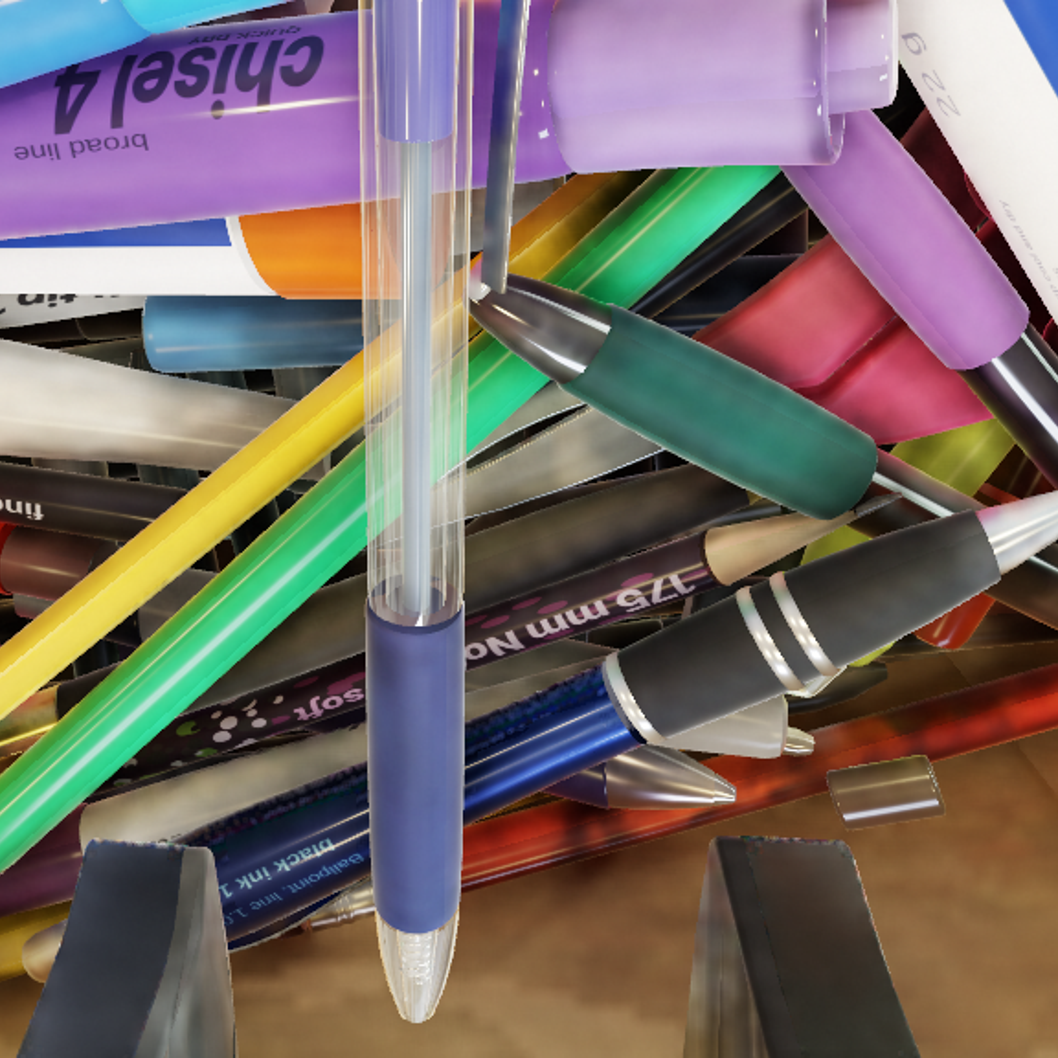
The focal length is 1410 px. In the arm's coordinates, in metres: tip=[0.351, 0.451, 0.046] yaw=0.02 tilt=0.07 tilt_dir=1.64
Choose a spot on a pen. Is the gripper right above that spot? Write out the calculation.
Pen: at (675, 405)
Going straight down, the gripper lands at: (459, 558)
Error right in the picture ≈ 0.021 m
Error up in the picture ≈ 0.012 m
Picture right, in the arm's axes = (cos(yaw), sin(yaw)) = (cos(0.02), sin(0.02)) = (1.000, 0.020)
Picture up, in the arm's axes = (-sin(yaw), cos(yaw)) = (-0.020, 1.000)
Move = error right × picture right + error up × picture up = 0.021 × (1.000, 0.020) + 0.012 × (-0.020, 1.000) = (0.021, 0.012) m
Target = tip + move = (0.351, 0.451) + (0.021, 0.012) = (0.372, 0.463) m
Length of the move = √(0.021² + 0.012²) = 0.024 m
Lined up (within 0.02 m)? 0.024 ≥ 0.02, so no
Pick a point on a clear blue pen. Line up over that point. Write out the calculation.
Clear blue pen: at (414, 891)
Going straight down, the gripper lands at: (459, 558)
Error right in the picture ≈ -0.005 m
Error up in the picture ≈ -0.039 m
Picture right, in the arm's axes = (cos(yaw), sin(yaw)) = (cos(0.02), sin(0.02)) = (1.000, 0.020)
Picture up, in the arm's axes = (-sin(yaw), cos(yaw)) = (-0.020, 1.000)
Move = error right × picture right + error up × picture up = -0.005 × (1.000, 0.020) + (-0.039) × (-0.020, 1.000) = (-0.004, -0.039) m
Target = tip + move = (0.351, 0.451) + (-0.004, -0.039) = (0.347, 0.412) m
Length of the move = √((-0.004)² + (-0.039)²) = 0.039 m
Lined up to begin with (within 0.02 m)? 0.039 ≥ 0.02, so no
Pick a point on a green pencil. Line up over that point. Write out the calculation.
Green pencil: at (144, 684)
Going straight down, the gripper lands at: (459, 558)
Error right in the picture ≈ -0.035 m
Error up in the picture ≈ -0.024 m
Picture right, in the arm's axes = (cos(yaw), sin(yaw)) = (cos(0.02), sin(0.02)) = (1.000, 0.020)
Picture up, in the arm's axes = (-sin(yaw), cos(yaw)) = (-0.020, 1.000)
Move = error right × picture right + error up × picture up = -0.035 × (1.000, 0.020) + (-0.024) × (-0.020, 1.000) = (-0.035, -0.025) m
Target = tip + move = (0.351, 0.451) + (-0.035, -0.025) = (0.316, 0.426) m
Length of the move = √((-0.035)² + (-0.025)²) = 0.043 m
Lined up to begin with (within 0.02 m)? 0.043 ≥ 0.02, so no
